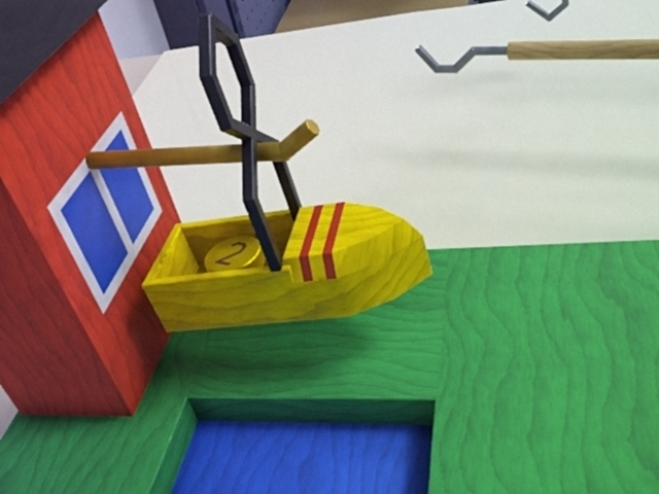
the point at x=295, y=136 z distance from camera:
20.1cm
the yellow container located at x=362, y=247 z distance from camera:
21.1cm
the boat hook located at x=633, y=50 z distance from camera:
31.1cm
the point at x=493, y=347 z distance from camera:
23.1cm
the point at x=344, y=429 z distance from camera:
23.3cm
